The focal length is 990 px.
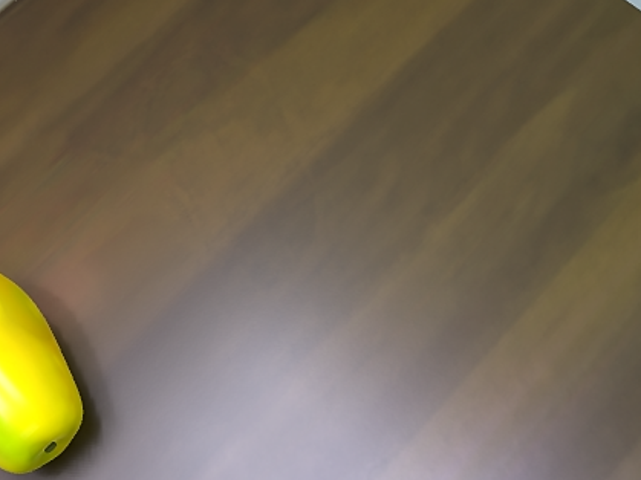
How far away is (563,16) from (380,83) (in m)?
0.11

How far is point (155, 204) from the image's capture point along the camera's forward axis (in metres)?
0.52

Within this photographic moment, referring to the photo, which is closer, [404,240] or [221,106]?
[404,240]

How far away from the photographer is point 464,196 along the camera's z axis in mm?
500

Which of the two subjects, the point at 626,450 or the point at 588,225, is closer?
the point at 626,450

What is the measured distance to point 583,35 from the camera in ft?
1.73

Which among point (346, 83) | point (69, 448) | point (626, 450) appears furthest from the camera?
point (346, 83)

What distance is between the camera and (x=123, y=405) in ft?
1.57

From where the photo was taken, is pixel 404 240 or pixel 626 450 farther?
pixel 404 240

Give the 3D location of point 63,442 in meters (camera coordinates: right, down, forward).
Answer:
(-0.117, 0.092, 0.450)

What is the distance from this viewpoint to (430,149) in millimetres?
513

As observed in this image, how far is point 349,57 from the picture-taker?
1.776 ft

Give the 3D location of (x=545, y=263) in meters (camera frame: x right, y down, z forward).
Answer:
(0.108, 0.011, 0.480)

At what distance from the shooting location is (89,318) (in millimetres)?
499

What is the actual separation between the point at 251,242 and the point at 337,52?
120mm

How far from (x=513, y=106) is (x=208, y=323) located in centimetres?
19.3

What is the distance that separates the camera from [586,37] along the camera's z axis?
0.53 m

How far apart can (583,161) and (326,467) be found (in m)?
0.20

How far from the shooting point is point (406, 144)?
0.52m

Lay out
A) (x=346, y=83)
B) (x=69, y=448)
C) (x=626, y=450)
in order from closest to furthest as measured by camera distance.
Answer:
1. (x=626, y=450)
2. (x=69, y=448)
3. (x=346, y=83)

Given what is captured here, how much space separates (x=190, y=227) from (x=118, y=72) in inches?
4.34

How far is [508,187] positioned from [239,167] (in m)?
0.14

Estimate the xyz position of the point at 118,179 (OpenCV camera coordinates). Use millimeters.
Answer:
(-109, -33, 529)
